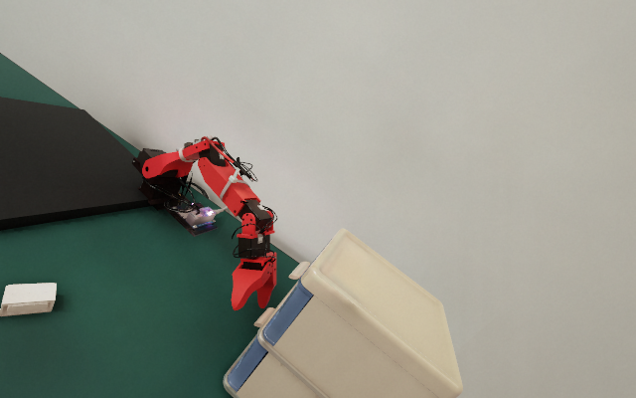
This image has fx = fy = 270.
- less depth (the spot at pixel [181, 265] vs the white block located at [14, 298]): white block located at [14, 298]
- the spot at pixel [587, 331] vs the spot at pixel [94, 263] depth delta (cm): 16.6
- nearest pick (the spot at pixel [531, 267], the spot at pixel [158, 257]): spot at pixel [158, 257]
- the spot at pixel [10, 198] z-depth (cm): 29.3
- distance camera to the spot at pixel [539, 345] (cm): 49.3
